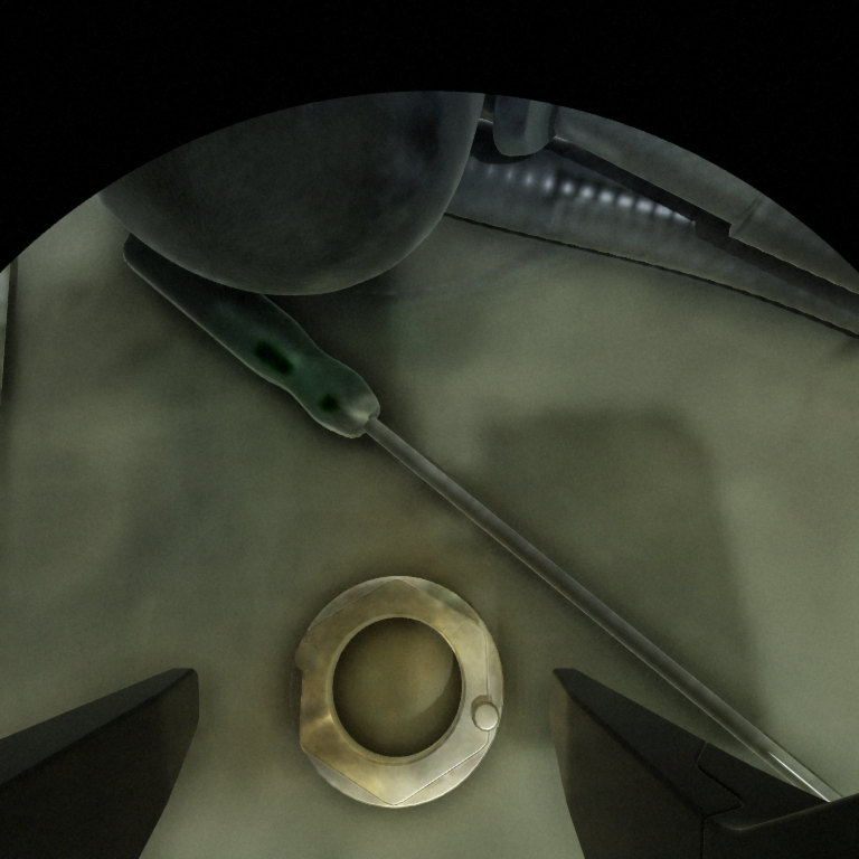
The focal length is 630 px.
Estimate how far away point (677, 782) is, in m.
0.07
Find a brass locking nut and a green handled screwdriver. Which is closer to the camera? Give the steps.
Brass locking nut: pixel (418, 771), depth ≈ 12.2 cm
Green handled screwdriver: pixel (284, 359), depth ≈ 15.1 cm
Depths: 12.2 < 15.1
Answer: brass locking nut
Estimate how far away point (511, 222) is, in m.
0.17
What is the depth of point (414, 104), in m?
0.11
